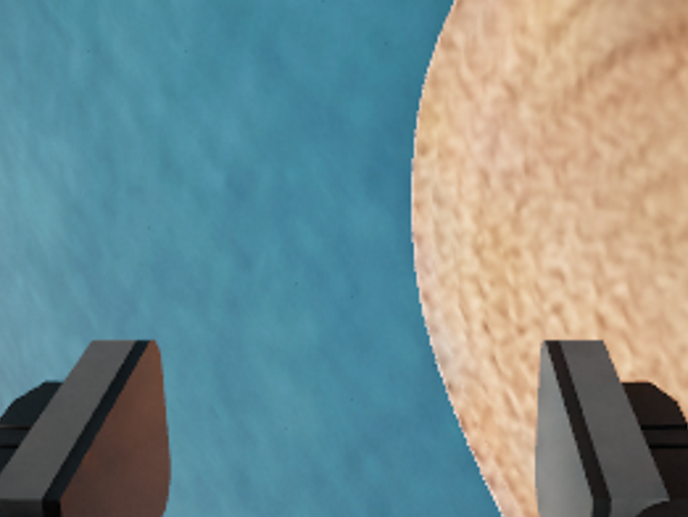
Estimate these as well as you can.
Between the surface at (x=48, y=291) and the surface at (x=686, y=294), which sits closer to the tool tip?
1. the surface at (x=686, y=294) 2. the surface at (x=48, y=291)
1.

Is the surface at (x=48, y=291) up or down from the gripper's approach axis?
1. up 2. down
2.

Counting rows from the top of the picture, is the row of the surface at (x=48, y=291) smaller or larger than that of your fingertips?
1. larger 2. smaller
2.

